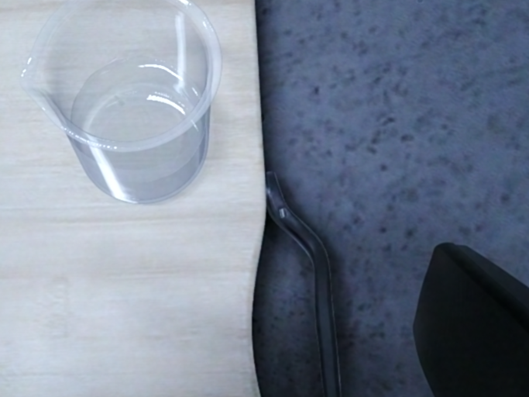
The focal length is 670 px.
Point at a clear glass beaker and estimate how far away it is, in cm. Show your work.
Pixel: (151, 145)
Endpoints: (68, 137), (214, 28)
Size in pixels = sqrt((214 - 68)**2 + (137 - 28)**2) = 182 px
Actual size ~ 4.7 cm
Distance from the camera = focal length * actual size / size in pixels = 670 * 4.7 / 182 = 17.3 cm
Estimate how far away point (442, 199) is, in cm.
24.3
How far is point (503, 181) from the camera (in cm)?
24.5
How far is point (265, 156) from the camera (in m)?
0.249
